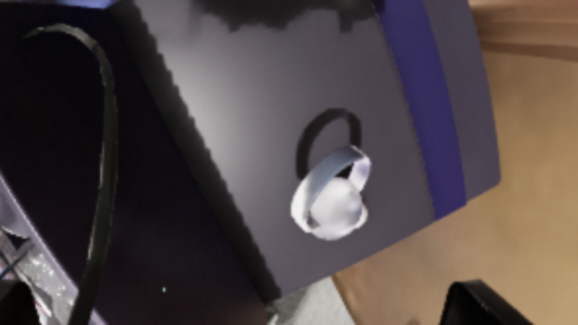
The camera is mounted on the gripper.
how much to move the arm left or right and up or down so it lines up with the spot at pixel x=213, y=40
[1] right 2.6 centimetres; up 10.2 centimetres
[2] left 2.6 centimetres; down 10.2 centimetres
[3] left 2.6 centimetres; up 10.2 centimetres
[4] right 2.6 centimetres; down 10.2 centimetres
Answer:
3
With a tolerance of 4.3 centimetres, is the gripper pointed at the spot at pixel x=61, y=266?
[1] Yes
[2] No
Answer:
2
Operator question: how far should I jog the arm left/right and up/down to center on the spot at pixel x=32, y=42?
[1] left 12.4 centimetres; up 8.4 centimetres
[2] left 12.4 centimetres; down 8.4 centimetres
[3] right 12.4 centimetres; down 8.4 centimetres
[4] right 12.4 centimetres; up 8.4 centimetres
Answer:
1
What is the projected distance from the fingertips to the spot at pixel x=32, y=42 along the approach direction?
[1] 7.1 centimetres
[2] 12.8 centimetres
Answer:
2
Would the spot at pixel x=213, y=40 remain out ahead of the end effector after it moves 50 centimetres forward?
[1] No
[2] Yes
Answer:
1
